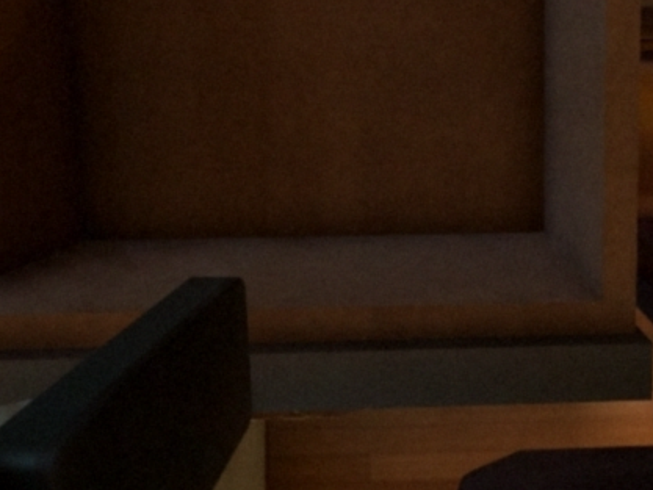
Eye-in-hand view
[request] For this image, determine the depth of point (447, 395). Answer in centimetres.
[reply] 13.7
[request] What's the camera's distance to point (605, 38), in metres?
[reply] 0.115
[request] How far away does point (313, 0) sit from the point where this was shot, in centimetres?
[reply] 19.0
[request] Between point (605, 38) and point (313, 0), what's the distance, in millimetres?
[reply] 106
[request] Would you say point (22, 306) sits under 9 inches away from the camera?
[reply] Yes.
